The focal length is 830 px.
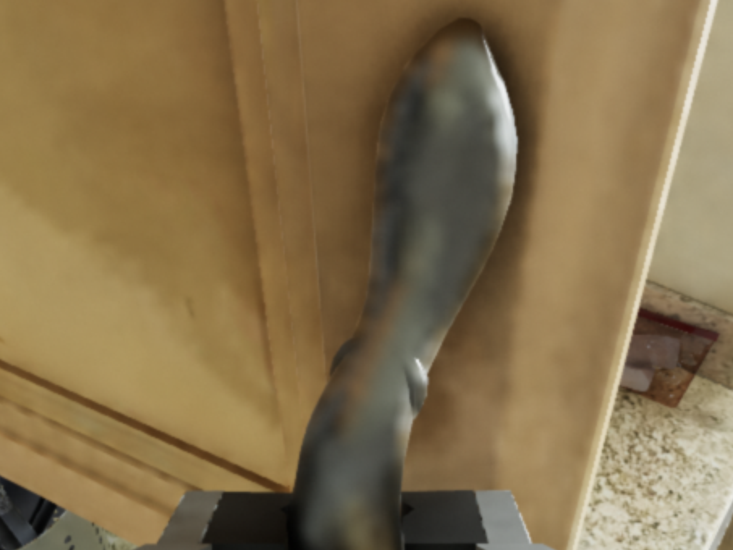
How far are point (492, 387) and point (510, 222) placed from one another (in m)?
0.027

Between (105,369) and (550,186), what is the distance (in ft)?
0.404

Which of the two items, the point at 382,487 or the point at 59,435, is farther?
the point at 59,435

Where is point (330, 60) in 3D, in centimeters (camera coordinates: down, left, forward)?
(-2.4, 0.4, 9.3)

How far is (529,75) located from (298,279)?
0.171 ft

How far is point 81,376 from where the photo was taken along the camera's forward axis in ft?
0.620

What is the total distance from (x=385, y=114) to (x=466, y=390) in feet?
0.151

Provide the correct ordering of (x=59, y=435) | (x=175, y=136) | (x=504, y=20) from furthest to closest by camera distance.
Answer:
(x=59, y=435) → (x=175, y=136) → (x=504, y=20)

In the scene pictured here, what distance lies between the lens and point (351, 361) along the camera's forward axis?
3.33 inches

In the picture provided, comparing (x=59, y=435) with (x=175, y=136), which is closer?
(x=175, y=136)

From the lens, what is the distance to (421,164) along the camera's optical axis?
81mm

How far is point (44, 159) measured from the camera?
0.481 ft

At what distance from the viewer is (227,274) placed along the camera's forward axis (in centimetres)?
14.1

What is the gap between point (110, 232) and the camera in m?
0.150

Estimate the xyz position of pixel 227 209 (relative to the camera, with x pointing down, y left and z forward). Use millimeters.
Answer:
(-10, 22, 131)

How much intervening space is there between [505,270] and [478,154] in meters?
0.023

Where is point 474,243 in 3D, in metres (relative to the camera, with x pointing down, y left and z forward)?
(-0.003, -0.011, 0.083)

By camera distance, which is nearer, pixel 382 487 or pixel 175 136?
pixel 382 487

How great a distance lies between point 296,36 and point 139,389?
10.7 centimetres

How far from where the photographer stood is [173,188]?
0.441ft

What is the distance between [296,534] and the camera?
0.298 ft

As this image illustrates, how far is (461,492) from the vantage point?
106mm

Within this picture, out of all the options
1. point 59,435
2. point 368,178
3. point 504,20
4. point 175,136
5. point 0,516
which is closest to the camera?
point 504,20
